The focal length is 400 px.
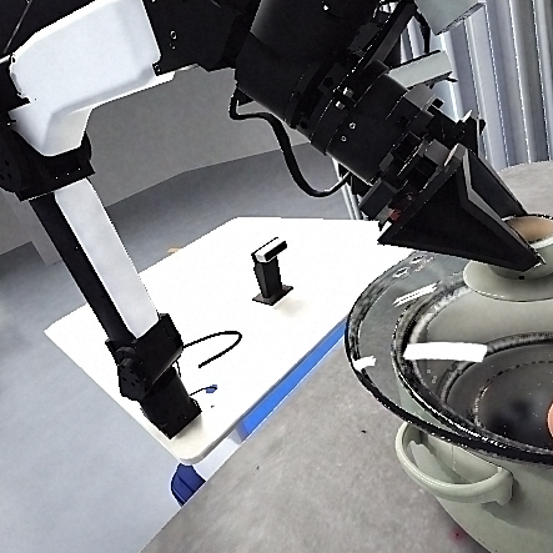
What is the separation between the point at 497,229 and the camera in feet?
0.685

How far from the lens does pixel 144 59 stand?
26.9 centimetres

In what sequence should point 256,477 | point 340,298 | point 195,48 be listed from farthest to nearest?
point 340,298
point 256,477
point 195,48

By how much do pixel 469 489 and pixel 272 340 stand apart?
44.6 centimetres

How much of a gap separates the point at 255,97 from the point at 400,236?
123 mm

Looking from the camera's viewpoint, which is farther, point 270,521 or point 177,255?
point 177,255

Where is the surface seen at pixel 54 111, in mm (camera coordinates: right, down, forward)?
(-189, -141, 331)

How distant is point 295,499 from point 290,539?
3.7 centimetres

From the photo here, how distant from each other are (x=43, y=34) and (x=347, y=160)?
254 millimetres

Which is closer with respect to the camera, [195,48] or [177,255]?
[195,48]

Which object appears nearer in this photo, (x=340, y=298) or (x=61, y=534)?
(x=340, y=298)

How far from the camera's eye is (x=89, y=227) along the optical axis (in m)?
0.416

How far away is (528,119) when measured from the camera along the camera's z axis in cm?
148.7

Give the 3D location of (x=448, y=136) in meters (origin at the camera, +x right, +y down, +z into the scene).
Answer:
(0.097, -0.080, 0.223)

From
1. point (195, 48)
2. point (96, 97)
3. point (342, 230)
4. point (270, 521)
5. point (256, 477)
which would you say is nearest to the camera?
point (195, 48)

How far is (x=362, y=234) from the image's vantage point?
0.923m

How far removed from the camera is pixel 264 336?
0.682m

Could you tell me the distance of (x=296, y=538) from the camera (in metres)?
0.373

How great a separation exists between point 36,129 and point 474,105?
1.758m

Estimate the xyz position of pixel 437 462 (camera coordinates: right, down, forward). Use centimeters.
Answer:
(11.4, 13.1, 29.4)

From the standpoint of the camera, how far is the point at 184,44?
0.237 meters

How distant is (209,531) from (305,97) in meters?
0.405

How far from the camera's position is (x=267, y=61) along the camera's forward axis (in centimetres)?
22.1
